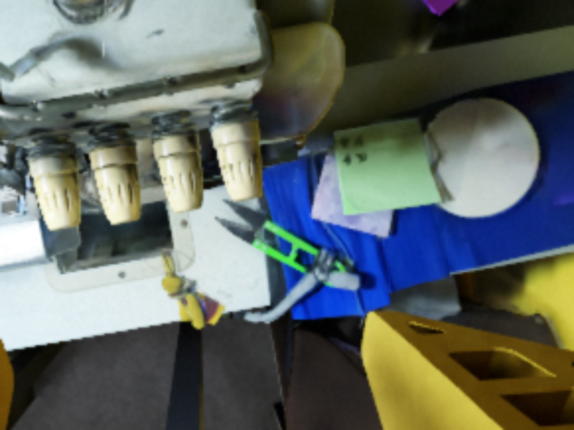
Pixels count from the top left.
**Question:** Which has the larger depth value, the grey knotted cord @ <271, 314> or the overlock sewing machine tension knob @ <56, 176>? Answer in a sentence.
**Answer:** The grey knotted cord lies farther out.

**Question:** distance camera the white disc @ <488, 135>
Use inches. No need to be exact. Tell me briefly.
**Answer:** About 16 in from the camera.

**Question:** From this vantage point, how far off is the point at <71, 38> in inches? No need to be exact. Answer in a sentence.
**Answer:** The camera is 6 in from the point at <71, 38>.

